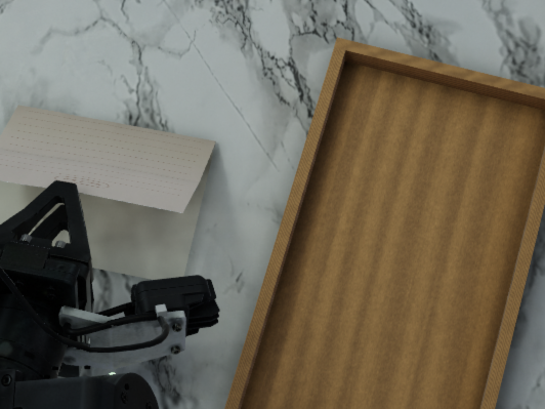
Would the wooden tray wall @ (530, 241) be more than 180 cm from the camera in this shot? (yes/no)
No.
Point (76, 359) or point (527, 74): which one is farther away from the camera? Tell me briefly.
When point (76, 359) and point (527, 74) are compared by camera distance, the farther is point (527, 74).
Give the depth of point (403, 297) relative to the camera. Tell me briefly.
Point (403, 297) has a depth from the camera of 102.9 cm.
